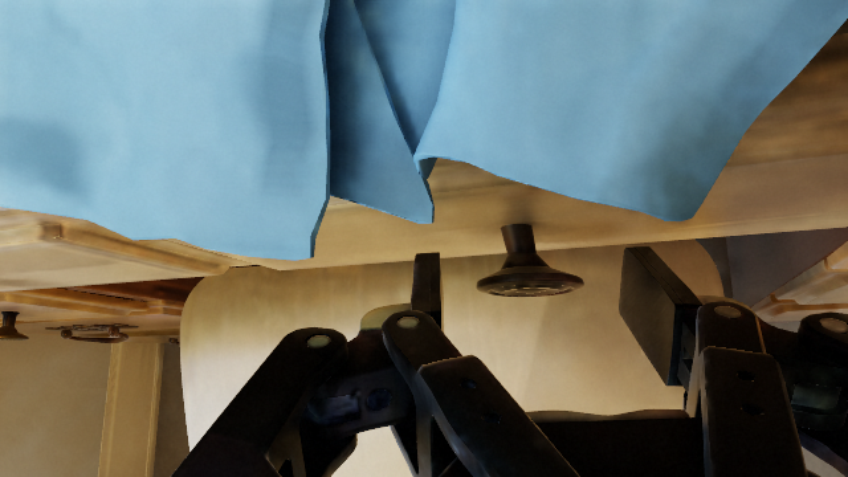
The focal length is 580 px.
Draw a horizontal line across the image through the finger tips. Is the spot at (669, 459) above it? no
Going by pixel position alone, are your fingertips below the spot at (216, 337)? no
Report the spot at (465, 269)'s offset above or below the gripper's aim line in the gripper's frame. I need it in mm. down by 113 millimetres
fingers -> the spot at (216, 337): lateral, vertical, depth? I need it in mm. left by 209 millimetres, down by 189 millimetres, forward by 275 millimetres
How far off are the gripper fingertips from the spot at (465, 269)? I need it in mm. 273 millimetres
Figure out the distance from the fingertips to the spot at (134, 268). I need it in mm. 166 millimetres
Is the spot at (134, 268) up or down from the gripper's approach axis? down
